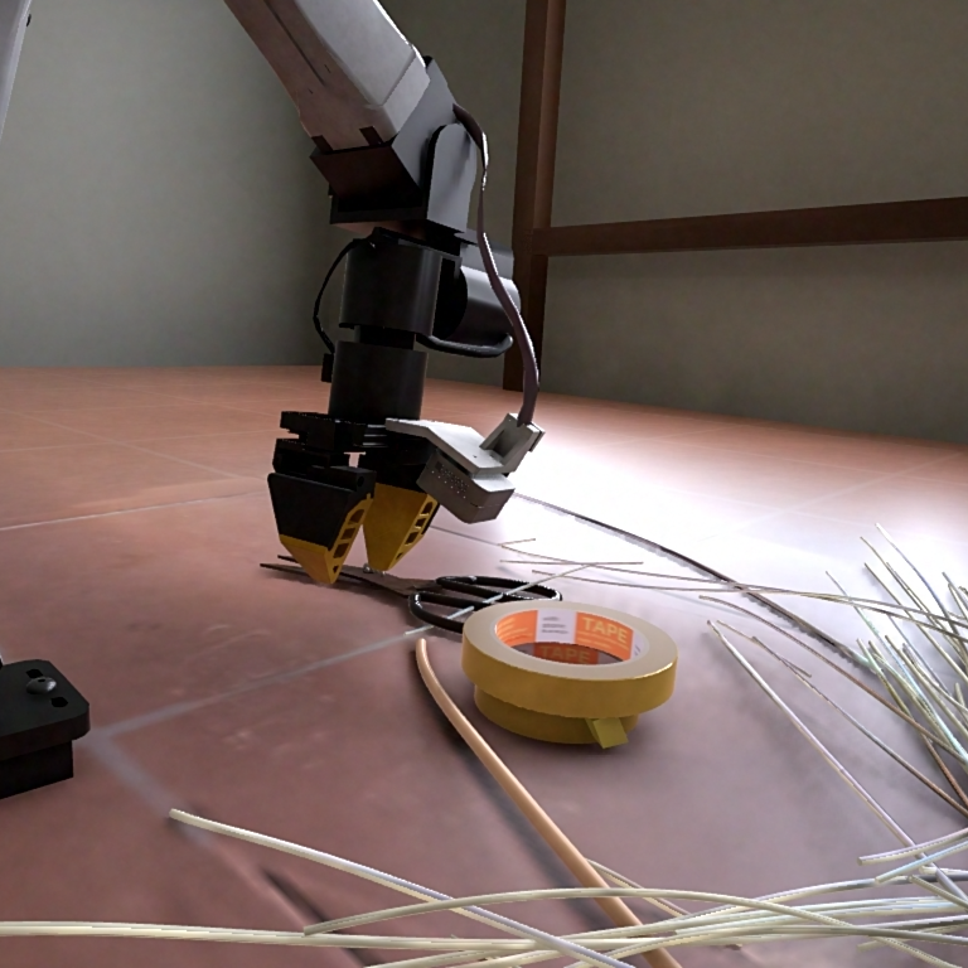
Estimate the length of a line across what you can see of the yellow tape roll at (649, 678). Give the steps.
Actual span ≈ 10.2 cm
Edge pixels: (461, 646), (675, 671)
Span in pixels = √((675 − 461)² + (671 − 646)²) = 215 px
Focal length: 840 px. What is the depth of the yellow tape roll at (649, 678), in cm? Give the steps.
Distance = focal length × actual span ÷ span in pixels = 840 × 10.2 ÷ 215 = 39.9 cm
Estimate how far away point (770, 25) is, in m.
1.817
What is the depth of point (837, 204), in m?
1.744
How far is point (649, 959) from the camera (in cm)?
23.6
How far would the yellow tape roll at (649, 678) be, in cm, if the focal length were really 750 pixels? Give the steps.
Distance = focal length × actual span ÷ span in pixels = 750 × 10.2 ÷ 215 = 35.6 cm
